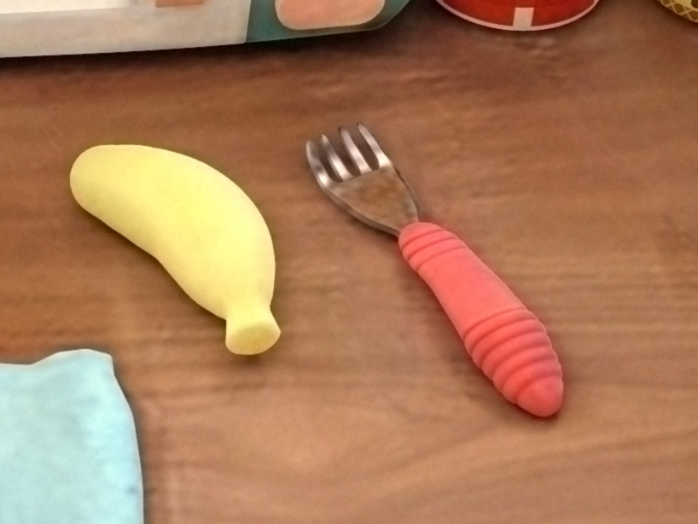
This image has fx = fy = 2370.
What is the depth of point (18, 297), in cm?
73.1
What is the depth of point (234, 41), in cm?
80.4
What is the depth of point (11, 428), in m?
0.679
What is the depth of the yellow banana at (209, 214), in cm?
76.8
